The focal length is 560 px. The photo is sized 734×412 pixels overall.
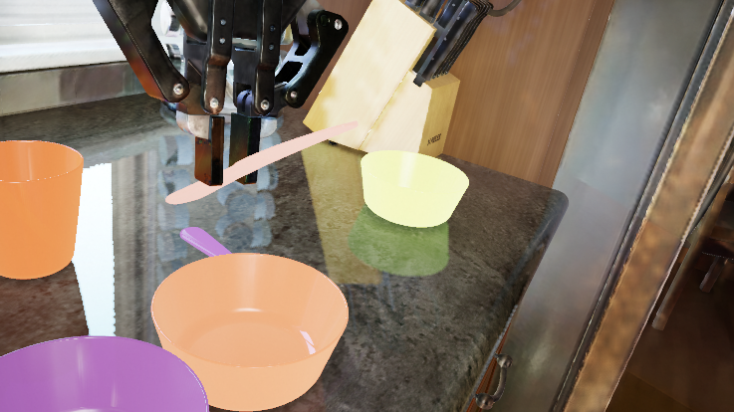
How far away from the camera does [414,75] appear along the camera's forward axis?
0.707 metres

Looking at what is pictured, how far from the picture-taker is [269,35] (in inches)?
11.18

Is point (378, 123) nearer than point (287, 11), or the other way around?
point (287, 11)

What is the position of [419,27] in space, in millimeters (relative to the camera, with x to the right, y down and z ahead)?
(64, -218, 682)

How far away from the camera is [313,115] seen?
2.608 feet

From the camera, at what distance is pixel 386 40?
707 millimetres

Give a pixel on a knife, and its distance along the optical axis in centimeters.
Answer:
(457, 26), 66.2 centimeters

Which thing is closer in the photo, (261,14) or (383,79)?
(261,14)

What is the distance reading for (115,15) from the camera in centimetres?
24.3

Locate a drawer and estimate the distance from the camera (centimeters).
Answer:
(482, 399), 56.2 centimeters

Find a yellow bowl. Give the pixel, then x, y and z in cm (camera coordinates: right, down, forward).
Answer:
[438,181], at (8.5, -2.9, 65.9)

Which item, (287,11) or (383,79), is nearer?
(287,11)

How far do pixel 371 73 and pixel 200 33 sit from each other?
0.476 meters

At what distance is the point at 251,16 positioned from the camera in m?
0.282

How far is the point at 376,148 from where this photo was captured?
0.764 m

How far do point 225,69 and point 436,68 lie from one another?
45.5cm

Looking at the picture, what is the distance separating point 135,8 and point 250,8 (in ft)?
0.187

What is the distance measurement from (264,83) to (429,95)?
43.8 cm

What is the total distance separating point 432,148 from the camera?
0.784m

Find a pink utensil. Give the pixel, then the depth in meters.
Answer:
(256,161), 0.272 meters

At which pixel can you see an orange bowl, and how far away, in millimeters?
(249, 336), 387 millimeters

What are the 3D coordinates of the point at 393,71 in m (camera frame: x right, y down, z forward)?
(0.034, -0.173, 0.715)
